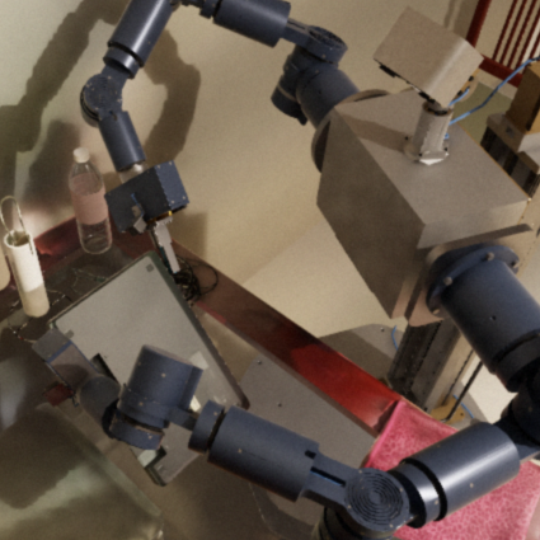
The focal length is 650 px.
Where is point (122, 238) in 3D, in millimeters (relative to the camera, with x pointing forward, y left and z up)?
(1470, 335, 72)

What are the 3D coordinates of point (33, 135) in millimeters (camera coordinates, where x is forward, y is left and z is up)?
(1327, 485, 276)

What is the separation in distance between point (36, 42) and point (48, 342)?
0.66 metres

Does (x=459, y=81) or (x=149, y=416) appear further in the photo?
(x=459, y=81)

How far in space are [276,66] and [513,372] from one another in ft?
4.23

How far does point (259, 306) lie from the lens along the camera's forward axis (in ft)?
4.47

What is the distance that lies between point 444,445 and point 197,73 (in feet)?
3.80

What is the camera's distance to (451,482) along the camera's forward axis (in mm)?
767

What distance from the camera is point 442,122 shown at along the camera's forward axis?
98.1 cm

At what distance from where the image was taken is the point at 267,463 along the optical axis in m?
0.68

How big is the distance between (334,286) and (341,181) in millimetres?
1386

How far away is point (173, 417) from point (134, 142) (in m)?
0.54

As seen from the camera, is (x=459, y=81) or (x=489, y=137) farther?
(x=489, y=137)

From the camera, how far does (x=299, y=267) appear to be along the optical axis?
2.55 metres

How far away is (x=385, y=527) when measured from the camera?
2.210 feet

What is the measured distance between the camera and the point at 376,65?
2.40m

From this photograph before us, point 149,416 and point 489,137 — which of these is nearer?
point 149,416

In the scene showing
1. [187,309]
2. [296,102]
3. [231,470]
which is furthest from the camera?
[296,102]

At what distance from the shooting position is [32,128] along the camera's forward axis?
4.320 feet

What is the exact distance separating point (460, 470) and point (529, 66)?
60.4cm

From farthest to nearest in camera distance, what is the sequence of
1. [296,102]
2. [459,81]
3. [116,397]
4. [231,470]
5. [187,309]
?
[296,102] → [187,309] → [459,81] → [116,397] → [231,470]

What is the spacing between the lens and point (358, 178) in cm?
107.1

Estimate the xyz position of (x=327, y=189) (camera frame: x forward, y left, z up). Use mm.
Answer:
(1189, -97, 138)
